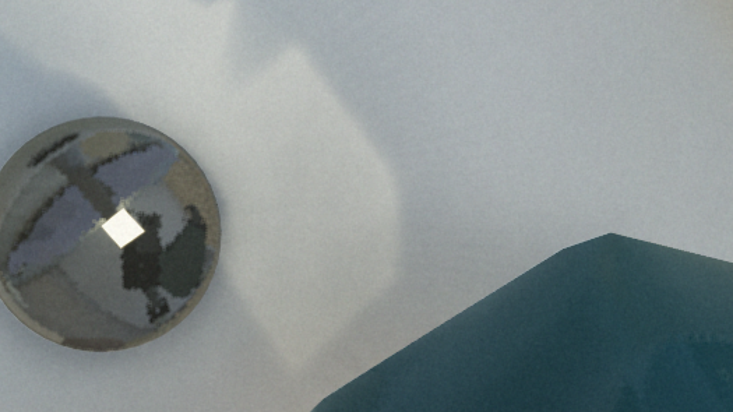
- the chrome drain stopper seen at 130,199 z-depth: 20 cm.
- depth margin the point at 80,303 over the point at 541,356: 12 cm.
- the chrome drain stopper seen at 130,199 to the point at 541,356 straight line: 15 cm.
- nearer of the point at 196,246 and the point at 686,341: The point at 686,341.
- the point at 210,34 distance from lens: 22 cm.
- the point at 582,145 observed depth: 23 cm.
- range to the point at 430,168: 23 cm.
